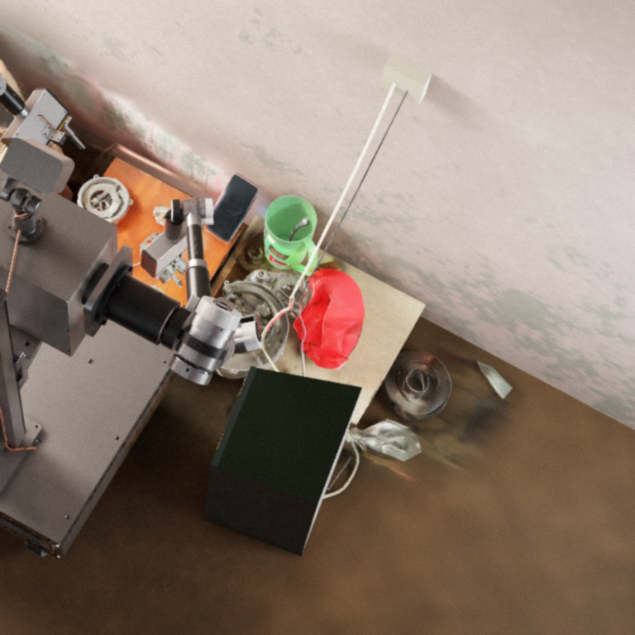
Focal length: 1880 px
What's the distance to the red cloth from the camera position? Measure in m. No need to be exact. Approx. 4.4 m
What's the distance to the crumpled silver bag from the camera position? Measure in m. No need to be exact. Approx. 4.5 m
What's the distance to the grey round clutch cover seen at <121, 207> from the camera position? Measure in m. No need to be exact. Approx. 4.6 m
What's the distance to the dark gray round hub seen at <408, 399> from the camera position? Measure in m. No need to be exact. Approx. 4.6 m
